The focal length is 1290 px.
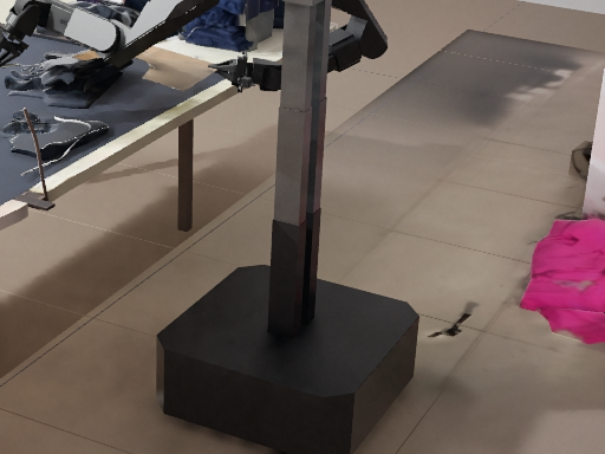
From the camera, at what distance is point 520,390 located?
389.2 cm

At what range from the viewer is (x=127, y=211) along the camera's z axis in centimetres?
492.8

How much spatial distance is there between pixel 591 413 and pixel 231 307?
43.47 inches

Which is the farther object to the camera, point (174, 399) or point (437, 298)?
point (437, 298)

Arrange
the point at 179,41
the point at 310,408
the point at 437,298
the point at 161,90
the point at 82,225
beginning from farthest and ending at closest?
the point at 82,225 → the point at 437,298 → the point at 179,41 → the point at 161,90 → the point at 310,408

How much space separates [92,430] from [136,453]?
16.5 cm

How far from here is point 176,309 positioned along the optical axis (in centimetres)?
424.7

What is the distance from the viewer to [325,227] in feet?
16.005

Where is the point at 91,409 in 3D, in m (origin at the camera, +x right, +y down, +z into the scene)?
(-0.602, 0.521, 3.687)

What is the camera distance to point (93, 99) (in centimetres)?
357.3

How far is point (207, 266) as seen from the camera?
4537 mm

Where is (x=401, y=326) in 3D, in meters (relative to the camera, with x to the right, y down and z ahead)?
(0.285, 0.288, 3.725)

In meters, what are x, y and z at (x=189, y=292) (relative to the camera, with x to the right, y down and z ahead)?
(-0.381, 0.221, 4.355)

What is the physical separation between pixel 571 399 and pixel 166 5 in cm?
170.6

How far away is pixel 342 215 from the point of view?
4.984 metres

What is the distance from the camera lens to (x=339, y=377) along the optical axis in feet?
11.342

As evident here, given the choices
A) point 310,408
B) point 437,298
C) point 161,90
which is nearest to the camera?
point 310,408

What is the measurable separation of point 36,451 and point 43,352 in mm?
518

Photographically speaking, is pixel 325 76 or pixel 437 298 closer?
pixel 325 76

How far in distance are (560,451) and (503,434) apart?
0.542 feet

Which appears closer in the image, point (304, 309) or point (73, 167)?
point (73, 167)

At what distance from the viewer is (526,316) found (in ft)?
14.172

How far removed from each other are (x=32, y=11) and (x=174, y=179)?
1948 mm
